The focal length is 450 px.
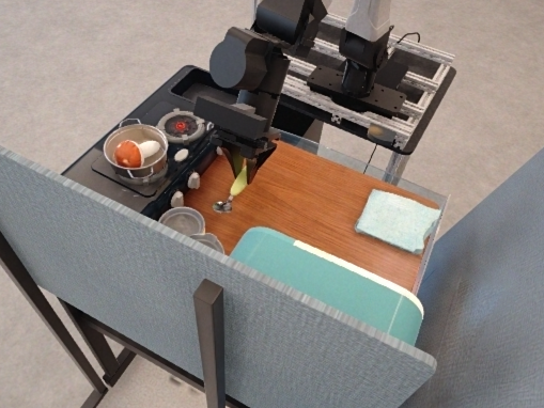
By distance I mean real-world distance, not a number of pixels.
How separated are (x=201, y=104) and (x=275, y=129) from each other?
147 millimetres

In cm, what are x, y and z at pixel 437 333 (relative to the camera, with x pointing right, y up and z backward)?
(24.9, -19.5, -67.7)

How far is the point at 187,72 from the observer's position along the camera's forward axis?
0.890 m

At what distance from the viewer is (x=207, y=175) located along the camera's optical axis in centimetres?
78.1

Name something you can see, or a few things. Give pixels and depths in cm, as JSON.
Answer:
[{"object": "light teal folded towel", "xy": [387, 220], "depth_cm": 73.5}, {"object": "metal pot", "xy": [152, 161], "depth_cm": 71.2}, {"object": "small spoon", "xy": [217, 208], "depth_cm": 69.0}]

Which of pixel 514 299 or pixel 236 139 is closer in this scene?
pixel 514 299

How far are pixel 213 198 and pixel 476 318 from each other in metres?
0.430

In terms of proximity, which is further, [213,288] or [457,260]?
[457,260]

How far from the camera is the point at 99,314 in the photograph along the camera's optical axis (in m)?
0.692

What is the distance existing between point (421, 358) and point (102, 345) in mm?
893

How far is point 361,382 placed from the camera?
0.417 meters

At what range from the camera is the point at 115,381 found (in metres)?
1.197

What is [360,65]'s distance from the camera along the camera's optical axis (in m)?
0.872

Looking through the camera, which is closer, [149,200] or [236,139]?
[236,139]

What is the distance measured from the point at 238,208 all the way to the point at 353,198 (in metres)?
0.198

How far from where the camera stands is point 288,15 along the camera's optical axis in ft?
1.878

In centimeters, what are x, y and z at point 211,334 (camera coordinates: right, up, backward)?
(-6.2, -13.3, -45.3)

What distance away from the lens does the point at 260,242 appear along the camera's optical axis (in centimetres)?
51.2
